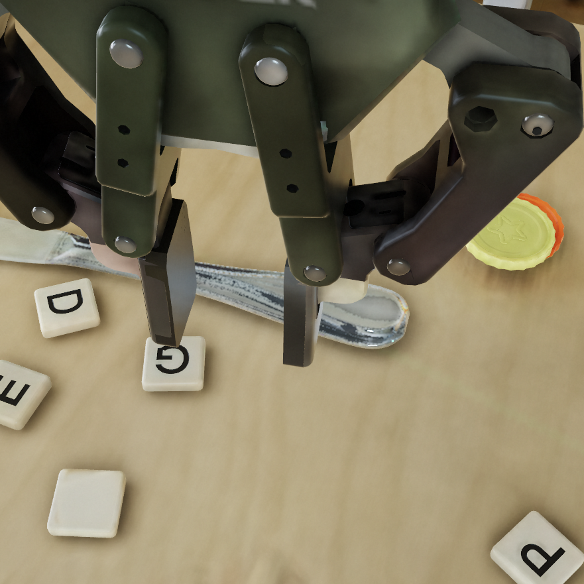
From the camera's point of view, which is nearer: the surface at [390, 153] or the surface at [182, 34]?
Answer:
surface at [182, 34]
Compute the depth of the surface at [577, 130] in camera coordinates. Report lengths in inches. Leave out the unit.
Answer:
6.1
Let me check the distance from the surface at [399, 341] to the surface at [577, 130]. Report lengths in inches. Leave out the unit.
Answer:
5.9
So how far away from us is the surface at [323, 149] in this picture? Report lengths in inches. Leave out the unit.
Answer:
6.6
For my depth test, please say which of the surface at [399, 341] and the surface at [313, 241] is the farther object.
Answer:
surface at [399, 341]
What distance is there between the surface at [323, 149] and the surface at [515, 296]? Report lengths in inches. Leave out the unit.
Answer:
6.3
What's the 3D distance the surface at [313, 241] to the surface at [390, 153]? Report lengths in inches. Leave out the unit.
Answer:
6.9
